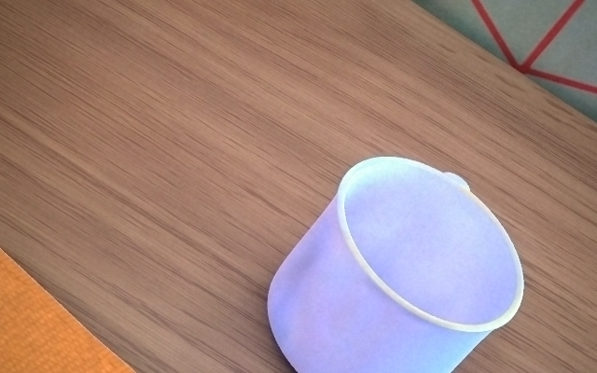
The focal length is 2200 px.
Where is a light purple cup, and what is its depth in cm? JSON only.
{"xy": [351, 306], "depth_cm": 52.0}
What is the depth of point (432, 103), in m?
0.648
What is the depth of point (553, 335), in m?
0.607
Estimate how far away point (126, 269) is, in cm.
53.7
